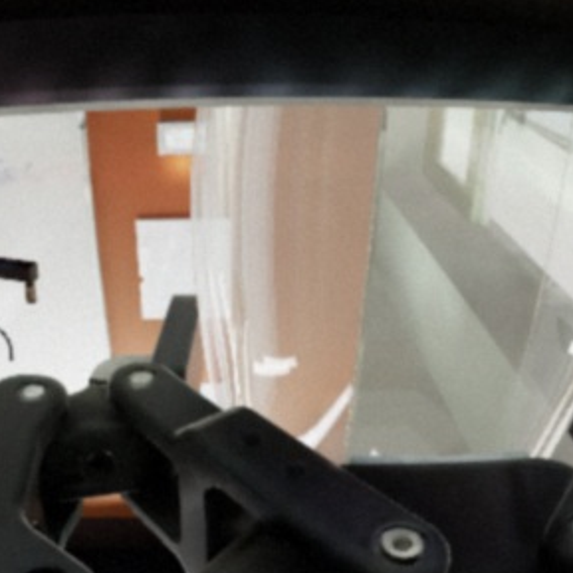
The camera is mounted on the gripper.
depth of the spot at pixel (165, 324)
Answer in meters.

Close to 0.136 meters.

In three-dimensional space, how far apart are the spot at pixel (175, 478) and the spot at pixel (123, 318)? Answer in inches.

About 73.4 inches apart.

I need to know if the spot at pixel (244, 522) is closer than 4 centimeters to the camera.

No.

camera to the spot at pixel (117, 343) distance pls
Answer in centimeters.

Its depth is about 196.2 centimeters.

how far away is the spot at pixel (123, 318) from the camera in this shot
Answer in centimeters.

It's 192.1 centimeters away.

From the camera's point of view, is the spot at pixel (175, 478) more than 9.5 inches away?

No.

